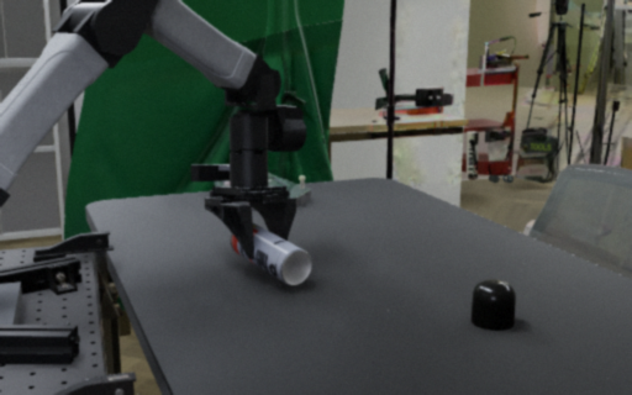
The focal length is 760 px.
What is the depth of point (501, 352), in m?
0.855
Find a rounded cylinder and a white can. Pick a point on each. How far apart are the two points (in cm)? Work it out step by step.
Rounded cylinder: at (488, 304), depth ≈ 90.9 cm
White can: at (290, 257), depth ≈ 103.2 cm
Gap across the image ≈ 24.6 cm
Depth gap = 103.2 - 90.9 = 12.3 cm
Straight-line distance = √(gap across the image² + depth gap²) = √(24.6² + 12.3²) = 27.5 cm
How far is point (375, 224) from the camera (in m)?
1.378
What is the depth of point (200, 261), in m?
1.166
